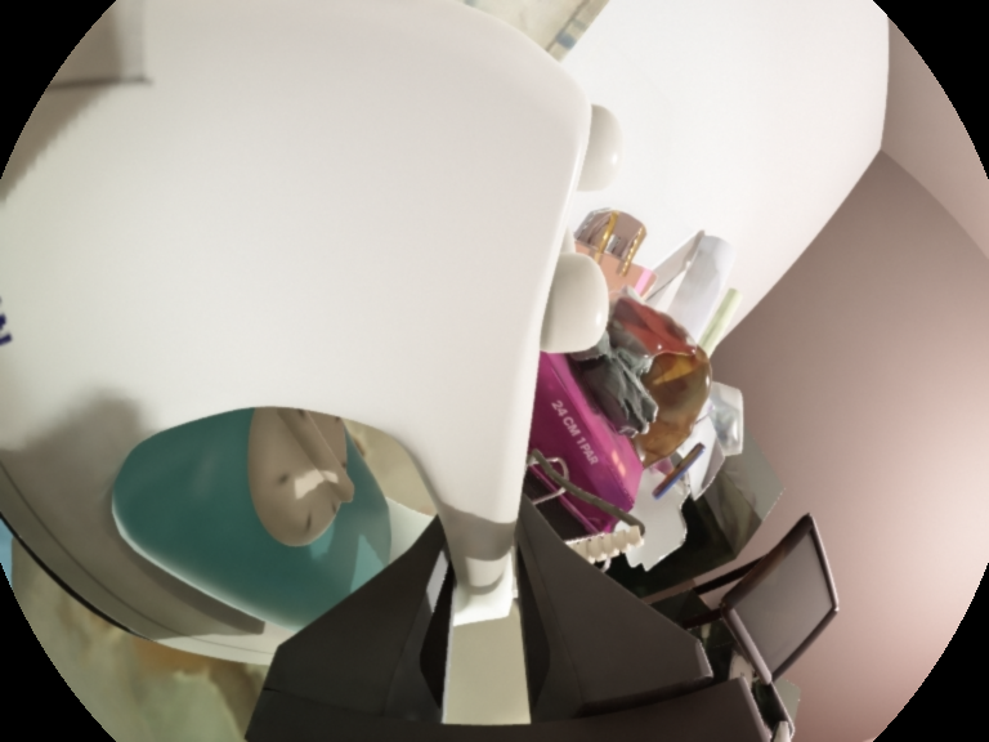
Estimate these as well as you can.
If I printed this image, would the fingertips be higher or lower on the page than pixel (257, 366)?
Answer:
lower
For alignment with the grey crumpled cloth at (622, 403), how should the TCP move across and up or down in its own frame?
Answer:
right: 15.7 cm, down: 10.9 cm
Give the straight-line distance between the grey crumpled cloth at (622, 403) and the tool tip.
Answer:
33.7 cm
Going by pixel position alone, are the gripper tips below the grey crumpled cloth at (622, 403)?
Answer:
yes
